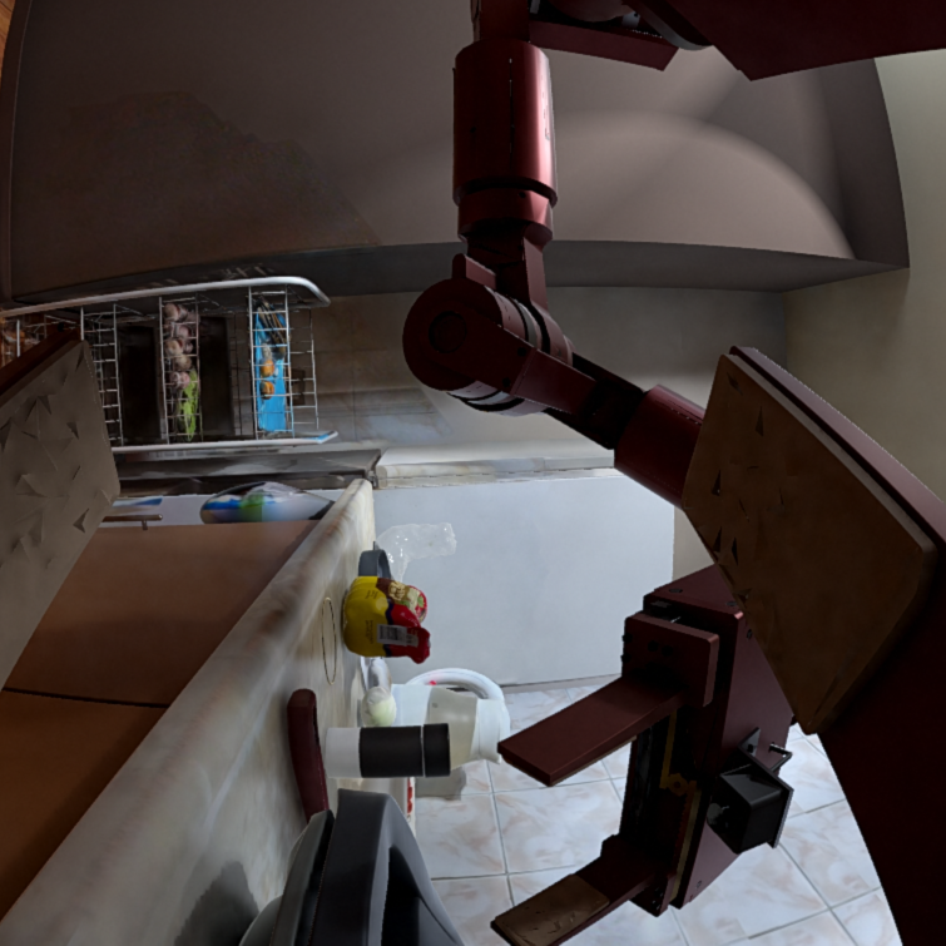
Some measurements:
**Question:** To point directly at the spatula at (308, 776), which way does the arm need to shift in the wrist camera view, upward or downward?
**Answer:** Down from the camera's view.

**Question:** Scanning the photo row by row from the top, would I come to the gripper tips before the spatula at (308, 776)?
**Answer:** Yes.

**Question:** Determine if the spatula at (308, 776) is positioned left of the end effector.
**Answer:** yes

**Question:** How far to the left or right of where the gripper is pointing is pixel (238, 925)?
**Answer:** Best guess: 3.0 inches left.

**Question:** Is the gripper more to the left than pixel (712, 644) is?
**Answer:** yes

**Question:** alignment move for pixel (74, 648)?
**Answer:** Adjust 9.9 inches left and 11.7 inches down.

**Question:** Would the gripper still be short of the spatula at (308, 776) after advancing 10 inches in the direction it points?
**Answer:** no

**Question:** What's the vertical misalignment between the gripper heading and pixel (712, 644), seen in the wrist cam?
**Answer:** Move 4.2 inches down.

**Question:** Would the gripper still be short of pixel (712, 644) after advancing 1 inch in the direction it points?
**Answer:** yes

